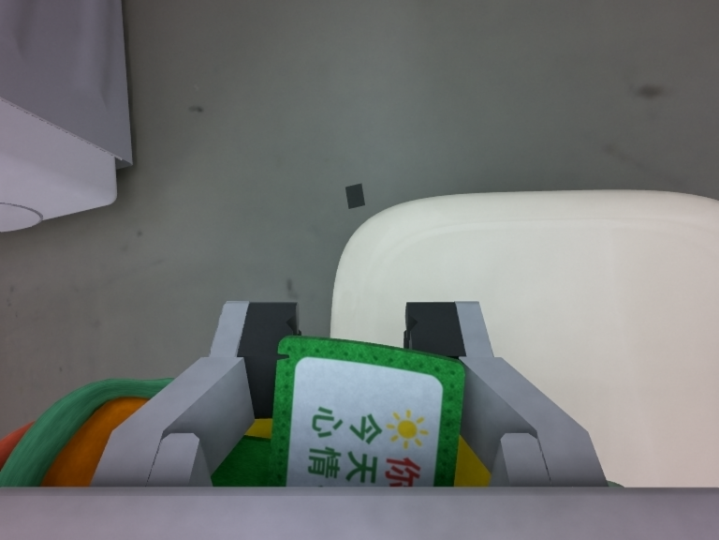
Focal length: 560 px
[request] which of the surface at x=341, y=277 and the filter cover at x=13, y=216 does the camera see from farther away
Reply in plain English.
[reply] Farther: the filter cover at x=13, y=216
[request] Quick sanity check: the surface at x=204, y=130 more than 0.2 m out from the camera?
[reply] Yep
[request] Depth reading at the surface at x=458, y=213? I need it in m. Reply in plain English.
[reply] Around 0.321 m.
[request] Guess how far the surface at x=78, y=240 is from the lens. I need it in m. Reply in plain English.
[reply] It's 0.576 m away.
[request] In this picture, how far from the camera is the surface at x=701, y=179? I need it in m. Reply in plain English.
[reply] I'd say 0.437 m.
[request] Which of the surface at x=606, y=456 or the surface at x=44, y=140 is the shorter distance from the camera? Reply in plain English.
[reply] The surface at x=606, y=456 is closer.
